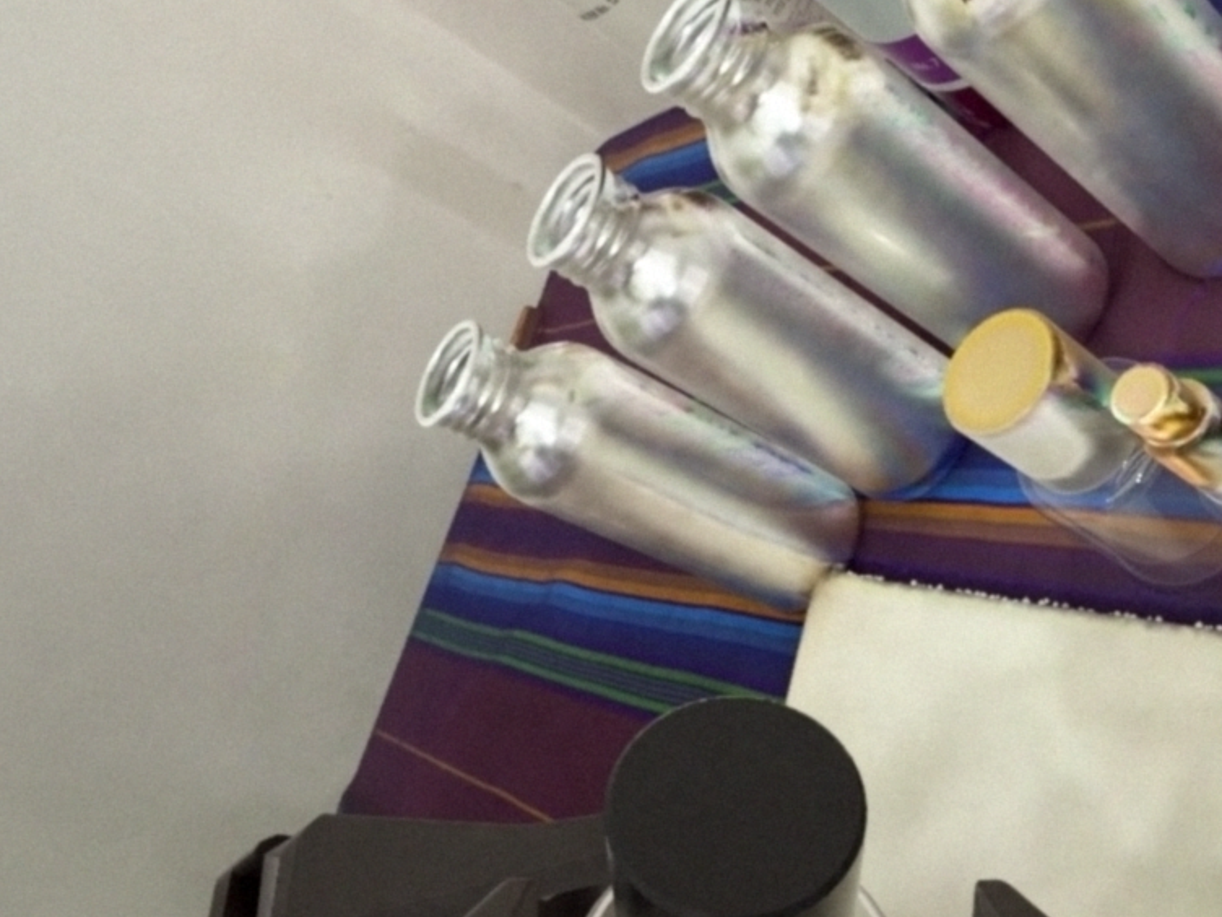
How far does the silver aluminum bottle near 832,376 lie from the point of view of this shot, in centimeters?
34.5 centimeters
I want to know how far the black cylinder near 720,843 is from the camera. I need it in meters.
0.115 meters
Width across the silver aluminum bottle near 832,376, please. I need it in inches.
2.1 inches
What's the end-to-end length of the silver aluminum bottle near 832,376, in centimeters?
15.6 centimeters
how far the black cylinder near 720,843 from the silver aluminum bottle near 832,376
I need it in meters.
0.239 meters
